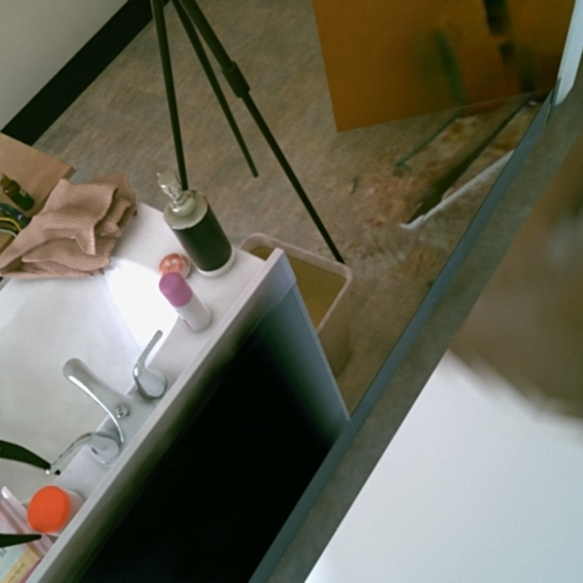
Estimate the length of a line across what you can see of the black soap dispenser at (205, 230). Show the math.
True size ≈ 6.3 cm
Endpoints: (182, 245), (218, 222)
Apparent size = √((218 − 182)² + (245 − 222)²) = 43 px
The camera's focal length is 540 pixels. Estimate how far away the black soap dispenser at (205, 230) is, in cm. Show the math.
Distance = focal length × true size / apparent size = 540 × 6.3 / 43 = 79.1 cm
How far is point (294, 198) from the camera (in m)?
2.008
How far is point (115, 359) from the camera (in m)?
0.971
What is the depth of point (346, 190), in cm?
194.8
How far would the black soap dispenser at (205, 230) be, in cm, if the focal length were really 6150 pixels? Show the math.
Distance = focal length × true size / apparent size = 6150 × 6.3 / 43 = 901.0 cm
